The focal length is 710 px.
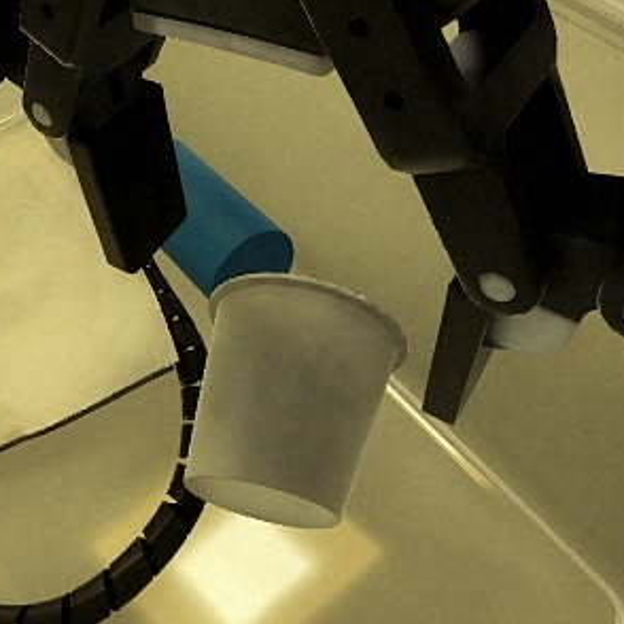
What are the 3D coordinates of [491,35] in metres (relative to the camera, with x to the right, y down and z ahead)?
(0.023, -0.037, 0.087)

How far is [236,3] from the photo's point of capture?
0.080 m

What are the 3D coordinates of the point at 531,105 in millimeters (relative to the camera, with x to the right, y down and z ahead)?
(30, -30, 93)

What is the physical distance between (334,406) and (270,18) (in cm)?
8.6

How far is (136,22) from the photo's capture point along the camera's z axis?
0.296ft

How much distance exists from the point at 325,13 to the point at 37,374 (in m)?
0.147

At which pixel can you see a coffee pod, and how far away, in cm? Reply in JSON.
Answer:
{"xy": [291, 404], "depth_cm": 14.2}

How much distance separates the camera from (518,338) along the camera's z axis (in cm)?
10.4

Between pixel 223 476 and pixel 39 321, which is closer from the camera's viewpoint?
pixel 223 476

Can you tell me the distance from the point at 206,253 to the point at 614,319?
0.128 meters

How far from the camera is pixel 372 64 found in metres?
0.071

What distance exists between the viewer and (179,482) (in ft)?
0.539

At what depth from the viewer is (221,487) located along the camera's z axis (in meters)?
0.145

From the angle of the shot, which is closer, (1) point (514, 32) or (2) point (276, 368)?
(1) point (514, 32)

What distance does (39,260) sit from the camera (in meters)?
0.213

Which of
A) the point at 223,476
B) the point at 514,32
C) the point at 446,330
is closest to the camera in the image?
the point at 514,32

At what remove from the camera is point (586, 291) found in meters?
0.090

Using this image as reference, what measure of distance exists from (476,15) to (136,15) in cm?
4.6
